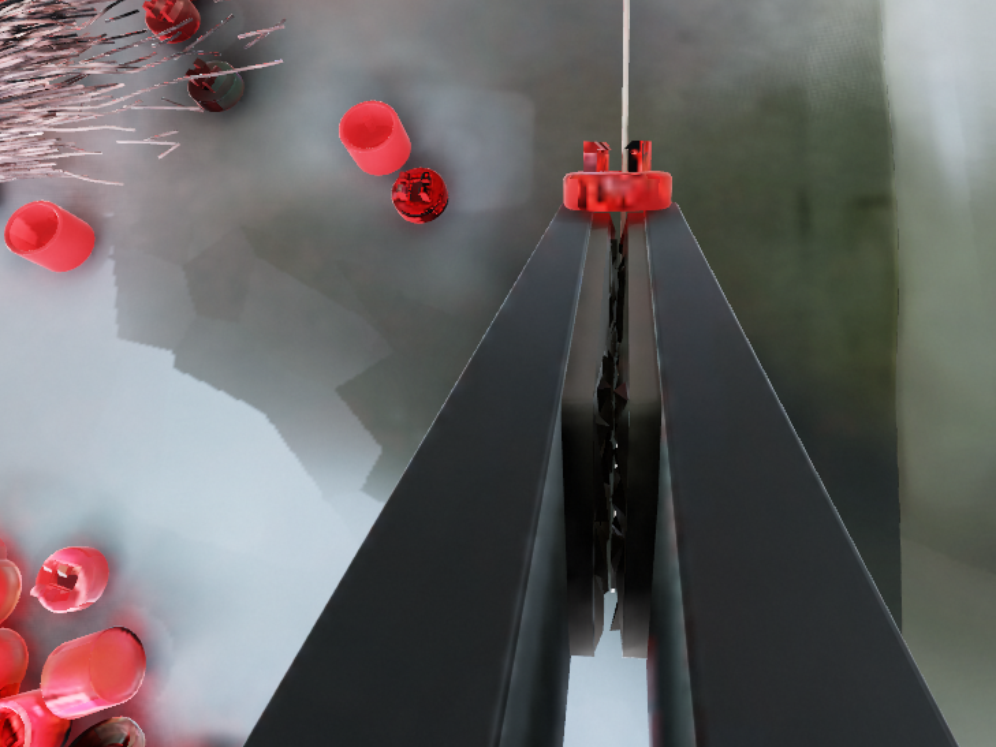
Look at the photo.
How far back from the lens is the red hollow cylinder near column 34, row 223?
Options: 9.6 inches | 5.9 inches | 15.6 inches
5.9 inches
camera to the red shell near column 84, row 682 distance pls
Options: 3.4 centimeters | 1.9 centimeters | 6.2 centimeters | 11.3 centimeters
11.3 centimeters
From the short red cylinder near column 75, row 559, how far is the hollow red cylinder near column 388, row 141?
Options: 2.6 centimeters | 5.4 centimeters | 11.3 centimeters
11.3 centimeters
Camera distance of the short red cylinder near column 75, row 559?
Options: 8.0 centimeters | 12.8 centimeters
12.8 centimeters
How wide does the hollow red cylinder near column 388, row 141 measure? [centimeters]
1.4 centimeters
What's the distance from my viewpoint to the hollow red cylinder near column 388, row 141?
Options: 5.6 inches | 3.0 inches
5.6 inches
